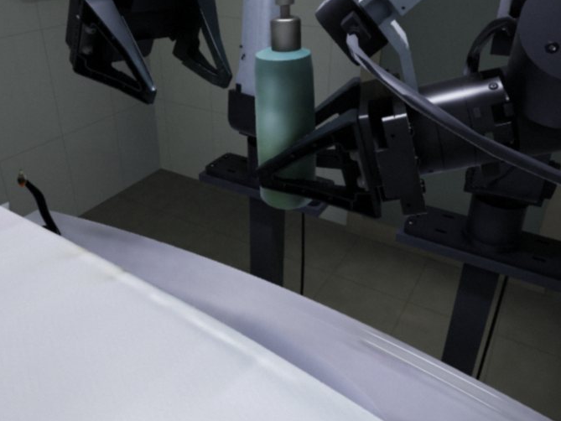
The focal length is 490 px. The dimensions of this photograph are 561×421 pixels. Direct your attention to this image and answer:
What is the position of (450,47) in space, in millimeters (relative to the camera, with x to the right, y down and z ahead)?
(585, -565, 1684)

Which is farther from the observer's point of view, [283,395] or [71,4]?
[71,4]

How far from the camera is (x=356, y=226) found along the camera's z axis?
2.21 metres

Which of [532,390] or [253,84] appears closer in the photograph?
[253,84]

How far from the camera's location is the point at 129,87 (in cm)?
35.6

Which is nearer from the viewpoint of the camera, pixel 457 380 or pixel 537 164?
pixel 537 164

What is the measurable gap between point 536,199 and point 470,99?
1.009ft

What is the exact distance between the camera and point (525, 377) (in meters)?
1.60

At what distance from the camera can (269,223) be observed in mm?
776

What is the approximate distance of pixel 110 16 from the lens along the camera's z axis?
0.33m

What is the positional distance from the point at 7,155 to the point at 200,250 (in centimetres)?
86.4

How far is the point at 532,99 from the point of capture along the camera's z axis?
0.783 feet

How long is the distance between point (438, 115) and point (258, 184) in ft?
1.77

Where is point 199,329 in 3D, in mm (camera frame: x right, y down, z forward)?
(-32, 46, 197)

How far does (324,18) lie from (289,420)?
21.4 centimetres

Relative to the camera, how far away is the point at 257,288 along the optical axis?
0.72m

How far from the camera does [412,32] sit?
5.642 feet
